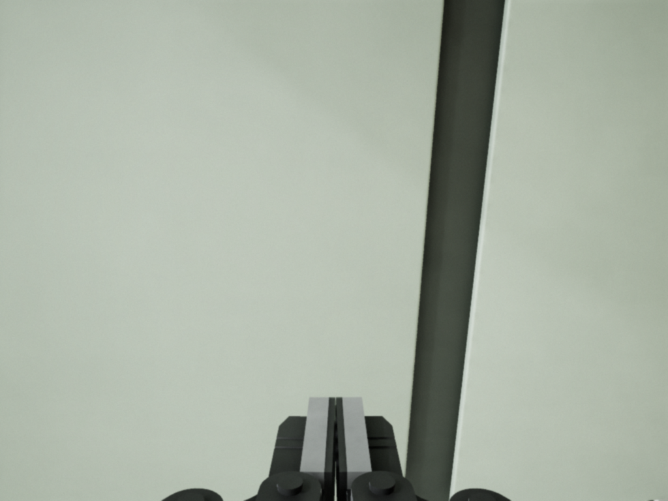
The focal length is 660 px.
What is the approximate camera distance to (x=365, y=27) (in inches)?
10.60

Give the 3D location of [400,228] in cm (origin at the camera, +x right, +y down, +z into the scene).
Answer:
(3.1, -1.0, 30.3)

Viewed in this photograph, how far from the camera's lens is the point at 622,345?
348mm

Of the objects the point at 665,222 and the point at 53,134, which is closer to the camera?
the point at 53,134

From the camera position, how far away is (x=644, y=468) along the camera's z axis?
0.382m

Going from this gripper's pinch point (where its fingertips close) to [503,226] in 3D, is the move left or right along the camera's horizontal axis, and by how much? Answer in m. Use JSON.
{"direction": "right", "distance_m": 0.080}

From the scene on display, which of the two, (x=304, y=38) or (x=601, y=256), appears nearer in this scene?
(x=304, y=38)

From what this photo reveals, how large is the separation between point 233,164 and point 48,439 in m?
0.159

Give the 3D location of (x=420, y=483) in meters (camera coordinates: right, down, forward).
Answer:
(0.048, 0.129, 0.363)

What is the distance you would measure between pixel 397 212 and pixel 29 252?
6.33 inches

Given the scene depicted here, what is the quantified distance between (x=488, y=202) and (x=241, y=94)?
0.124m

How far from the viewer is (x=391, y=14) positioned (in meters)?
0.269

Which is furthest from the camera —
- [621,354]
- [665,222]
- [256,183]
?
[621,354]

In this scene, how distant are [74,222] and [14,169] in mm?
31

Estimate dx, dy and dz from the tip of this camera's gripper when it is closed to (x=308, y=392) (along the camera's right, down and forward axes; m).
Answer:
(-0.013, 0.022, 0.160)

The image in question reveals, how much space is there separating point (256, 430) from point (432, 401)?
3.67 inches

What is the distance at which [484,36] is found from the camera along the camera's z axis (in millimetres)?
283

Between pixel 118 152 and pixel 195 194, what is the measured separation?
3.5 centimetres

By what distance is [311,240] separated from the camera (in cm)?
29.8

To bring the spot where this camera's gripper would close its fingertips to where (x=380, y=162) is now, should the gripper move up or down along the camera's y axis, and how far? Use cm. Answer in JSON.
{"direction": "up", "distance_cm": 8.8}

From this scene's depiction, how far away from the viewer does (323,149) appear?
0.284m

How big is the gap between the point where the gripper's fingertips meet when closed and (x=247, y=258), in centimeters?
14.3

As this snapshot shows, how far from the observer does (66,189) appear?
10.69 inches

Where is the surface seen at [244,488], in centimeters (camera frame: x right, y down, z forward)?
(-4.6, 12.3, 33.9)

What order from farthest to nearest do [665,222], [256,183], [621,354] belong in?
[621,354] > [665,222] > [256,183]

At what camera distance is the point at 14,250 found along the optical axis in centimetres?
27.6

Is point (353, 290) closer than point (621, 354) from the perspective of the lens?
Yes
